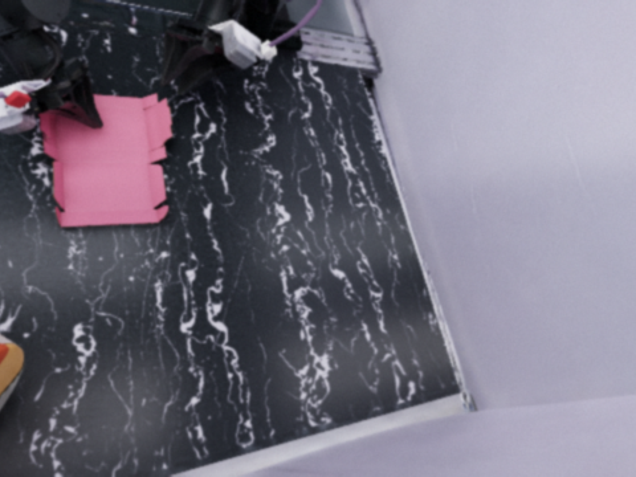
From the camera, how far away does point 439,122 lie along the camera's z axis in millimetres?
857

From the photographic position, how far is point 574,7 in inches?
24.54

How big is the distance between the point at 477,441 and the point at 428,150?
60.7 centimetres

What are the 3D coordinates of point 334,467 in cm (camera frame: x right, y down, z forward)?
(1.7, 22.8, 45.0)

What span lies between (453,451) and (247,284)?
0.401 m

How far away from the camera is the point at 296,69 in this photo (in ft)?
3.000

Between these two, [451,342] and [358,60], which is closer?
[451,342]

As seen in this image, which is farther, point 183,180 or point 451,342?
point 451,342

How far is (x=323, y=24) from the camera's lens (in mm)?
1005

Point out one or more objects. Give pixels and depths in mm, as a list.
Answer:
- unfolded paper box (118, 191): 665 mm

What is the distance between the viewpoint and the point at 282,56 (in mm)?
919

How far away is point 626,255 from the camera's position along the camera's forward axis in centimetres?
56.7

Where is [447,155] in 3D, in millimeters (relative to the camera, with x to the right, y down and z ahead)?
(241, -154, 838)

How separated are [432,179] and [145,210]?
523mm

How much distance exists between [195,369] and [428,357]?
38.6 cm

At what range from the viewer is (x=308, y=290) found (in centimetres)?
72.5

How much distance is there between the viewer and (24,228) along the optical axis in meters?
0.600
